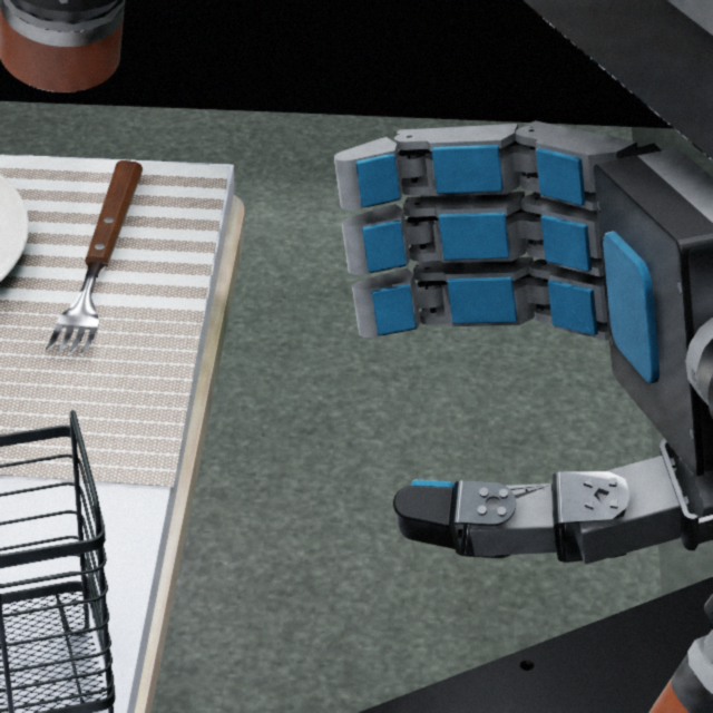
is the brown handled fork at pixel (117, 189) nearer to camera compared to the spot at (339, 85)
yes
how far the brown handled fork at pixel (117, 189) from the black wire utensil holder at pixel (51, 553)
0.46 m
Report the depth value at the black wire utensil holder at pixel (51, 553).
0.94 m
